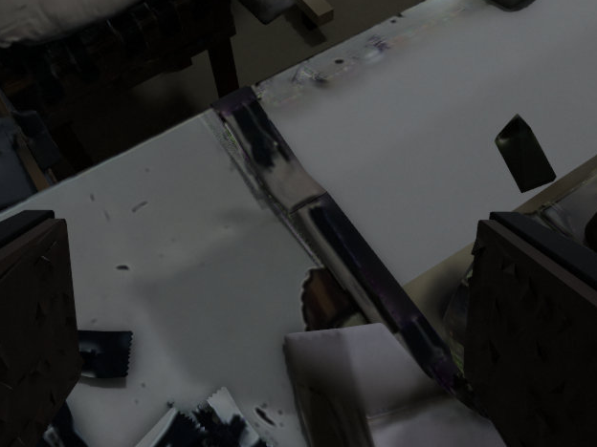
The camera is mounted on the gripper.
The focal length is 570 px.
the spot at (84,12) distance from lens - 83 centimeters.
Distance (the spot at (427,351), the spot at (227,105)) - 27 centimeters.
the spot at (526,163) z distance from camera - 26 centimeters.
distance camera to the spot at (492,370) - 7 centimeters.
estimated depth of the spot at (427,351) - 40 centimeters.
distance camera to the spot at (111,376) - 39 centimeters.
